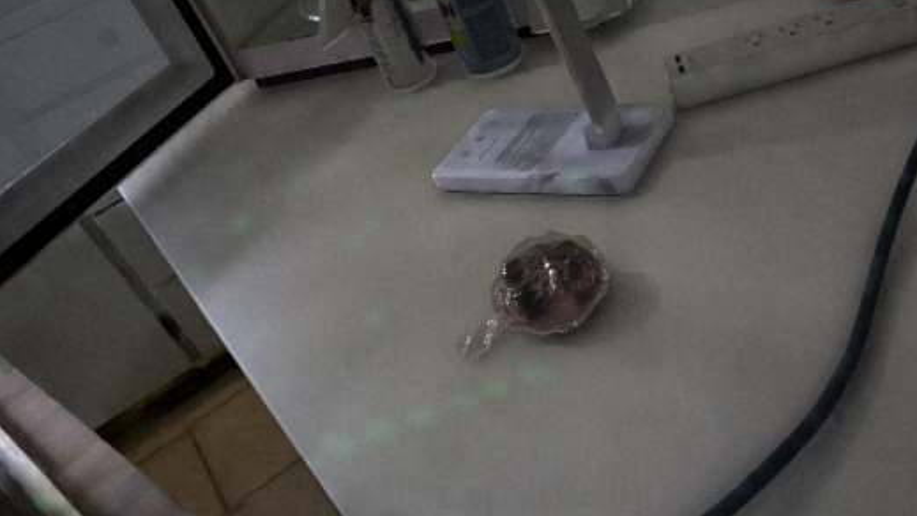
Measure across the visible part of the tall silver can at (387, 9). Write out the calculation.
Physical size ≈ 5.4 cm
Endpoints: (358, 21), (408, 1)
Size in the image = √((408 - 358)² + (21 - 1)²) = 54 px
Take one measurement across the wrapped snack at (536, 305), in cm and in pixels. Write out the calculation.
Physical size ≈ 5.7 cm
Endpoints: (498, 271), (566, 331)
Size in the image = √((566 - 498)² + (331 - 271)²) = 91 px
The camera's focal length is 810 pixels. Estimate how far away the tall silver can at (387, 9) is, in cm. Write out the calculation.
Depth = focal length · physical size / size in the image = 810 · 5.4 / 54 = 81.0 cm
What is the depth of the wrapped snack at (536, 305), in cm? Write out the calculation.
Depth = focal length · physical size / size in the image = 810 · 5.7 / 91 = 50.7 cm
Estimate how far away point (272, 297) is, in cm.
63.0
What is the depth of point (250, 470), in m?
1.60
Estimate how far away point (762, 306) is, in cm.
46.6
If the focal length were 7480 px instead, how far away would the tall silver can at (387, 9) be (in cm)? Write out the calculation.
Depth = focal length · physical size / size in the image = 7480 · 5.4 / 54 = 748.0 cm
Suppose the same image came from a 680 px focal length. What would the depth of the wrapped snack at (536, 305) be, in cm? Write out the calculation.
Depth = focal length · physical size / size in the image = 680 · 5.7 / 91 = 42.6 cm
